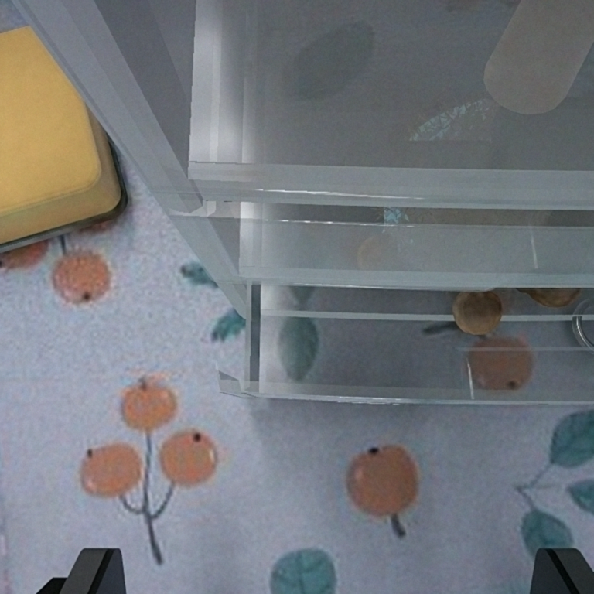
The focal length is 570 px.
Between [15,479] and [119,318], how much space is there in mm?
69

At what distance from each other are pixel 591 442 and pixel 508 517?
0.135ft

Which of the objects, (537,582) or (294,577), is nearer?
(537,582)

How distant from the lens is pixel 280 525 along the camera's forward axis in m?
0.204

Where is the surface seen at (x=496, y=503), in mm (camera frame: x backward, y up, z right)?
(-204, -74, 71)

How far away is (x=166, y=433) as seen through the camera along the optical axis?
21.1 cm

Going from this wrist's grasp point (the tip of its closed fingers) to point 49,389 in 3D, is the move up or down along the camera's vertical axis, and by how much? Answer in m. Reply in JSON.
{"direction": "up", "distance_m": 0.023}

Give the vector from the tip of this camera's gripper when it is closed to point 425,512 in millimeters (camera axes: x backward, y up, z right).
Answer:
(-79, -19, 40)

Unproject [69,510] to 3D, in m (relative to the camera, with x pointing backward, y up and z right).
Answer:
(-0.207, -0.078, -0.082)

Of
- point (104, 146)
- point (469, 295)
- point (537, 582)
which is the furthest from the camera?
point (104, 146)

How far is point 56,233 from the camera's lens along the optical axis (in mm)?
224

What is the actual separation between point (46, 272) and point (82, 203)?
3.6 cm

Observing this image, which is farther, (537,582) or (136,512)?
(136,512)

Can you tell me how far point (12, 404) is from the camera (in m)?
0.215

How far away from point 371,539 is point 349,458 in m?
0.029

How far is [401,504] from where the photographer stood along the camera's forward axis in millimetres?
204

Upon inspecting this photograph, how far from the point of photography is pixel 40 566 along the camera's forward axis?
0.203m

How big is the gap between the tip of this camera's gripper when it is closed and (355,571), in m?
0.086

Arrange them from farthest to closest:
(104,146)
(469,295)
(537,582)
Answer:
1. (104,146)
2. (469,295)
3. (537,582)

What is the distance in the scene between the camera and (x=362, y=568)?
0.200m

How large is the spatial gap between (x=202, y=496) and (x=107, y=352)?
65 mm

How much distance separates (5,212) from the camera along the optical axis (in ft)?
0.651

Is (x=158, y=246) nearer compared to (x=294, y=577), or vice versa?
(x=294, y=577)

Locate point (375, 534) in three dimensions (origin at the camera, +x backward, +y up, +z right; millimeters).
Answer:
(-203, -85, 28)

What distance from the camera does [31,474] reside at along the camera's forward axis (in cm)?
21.0

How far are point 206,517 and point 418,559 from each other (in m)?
0.077

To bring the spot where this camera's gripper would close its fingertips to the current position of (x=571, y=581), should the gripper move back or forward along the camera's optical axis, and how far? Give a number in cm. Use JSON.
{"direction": "back", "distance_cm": 2.0}
